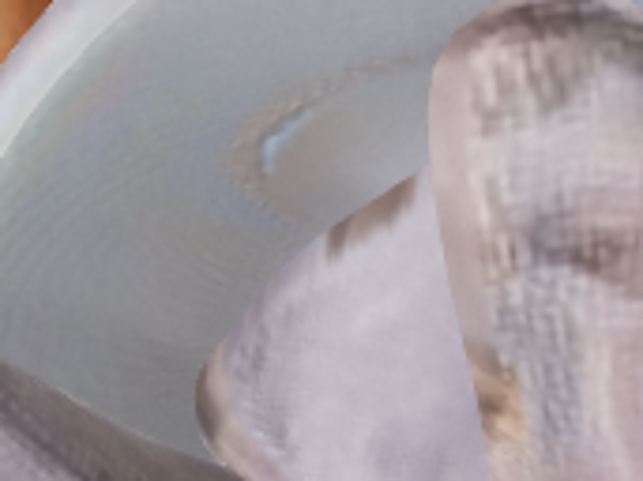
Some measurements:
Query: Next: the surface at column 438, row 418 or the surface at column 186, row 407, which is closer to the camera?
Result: surface at column 438, row 418
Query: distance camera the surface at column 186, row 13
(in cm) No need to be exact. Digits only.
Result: 9
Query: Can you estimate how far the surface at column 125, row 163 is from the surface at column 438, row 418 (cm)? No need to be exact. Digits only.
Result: 5
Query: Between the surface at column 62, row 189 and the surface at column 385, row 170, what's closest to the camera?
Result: surface at column 62, row 189
